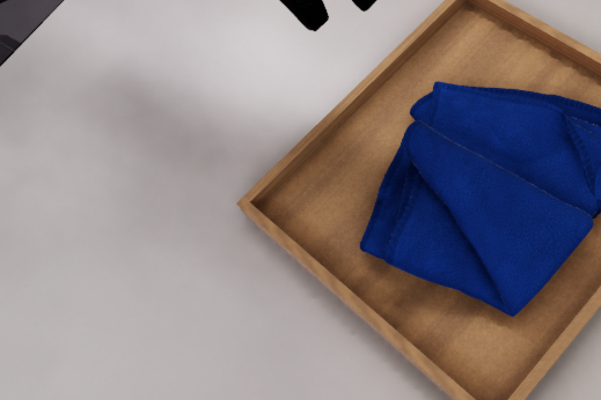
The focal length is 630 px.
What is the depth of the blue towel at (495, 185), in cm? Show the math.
True size ≈ 14.9 cm
Edges: (399, 145), (592, 226)
Size in the image = sqrt((592 - 399)^2 + (226 - 145)^2) = 209 px
Depth = focal length * true size / size in the image = 630 * 14.9 / 209 = 44.9 cm
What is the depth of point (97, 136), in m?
0.582
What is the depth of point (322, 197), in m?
0.514
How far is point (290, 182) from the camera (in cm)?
52.5
